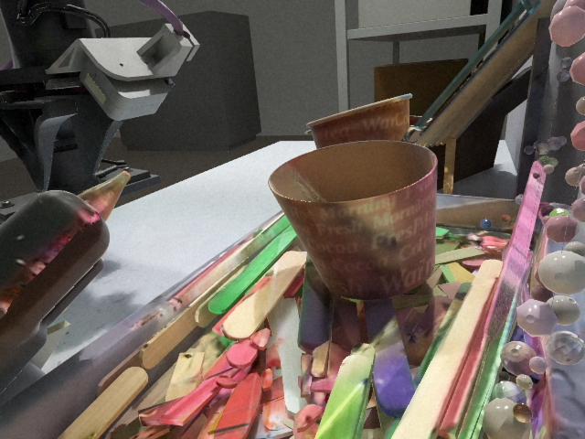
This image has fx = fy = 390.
The depth of the small brown paper cup seen at (349, 203) exceeds that of the beaded string seen at (556, 266) by 6.2 centimetres.
The camera's distance to the spot at (67, 41) comes out to 29.0 centimetres.
Looking at the spot at (476, 104) and the spot at (419, 263), the camera sits closer to the spot at (419, 263).
The distance from the camera to the spot at (394, 362) is 12.6 centimetres.
In camera coordinates, the spot at (287, 188) has a depth of 18.6 centimetres.
